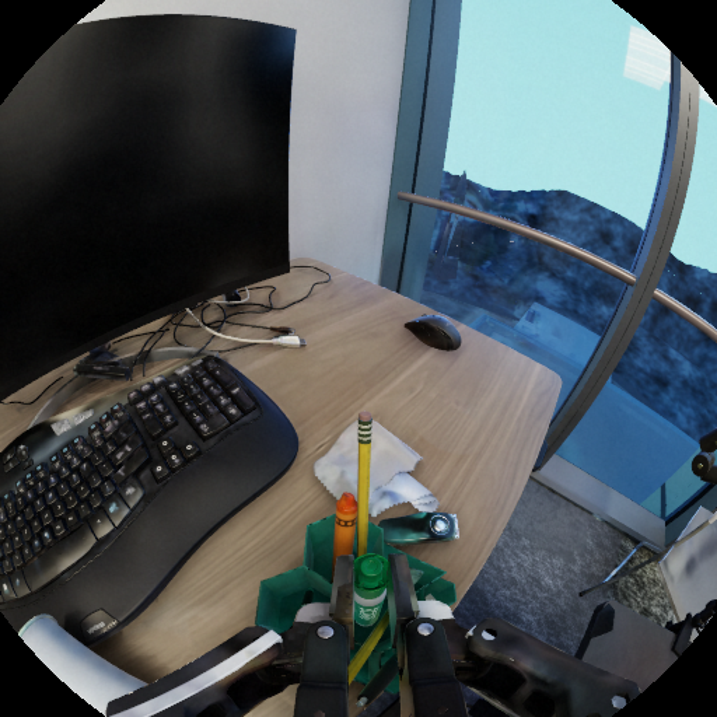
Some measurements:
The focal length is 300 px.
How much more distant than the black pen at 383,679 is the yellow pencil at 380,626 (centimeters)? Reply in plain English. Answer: Roughly 6.0 centimetres.
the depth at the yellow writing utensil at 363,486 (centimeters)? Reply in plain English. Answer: I'd say 17.1 centimetres.
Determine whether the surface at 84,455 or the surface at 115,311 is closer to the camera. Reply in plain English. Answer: It's the surface at 84,455.
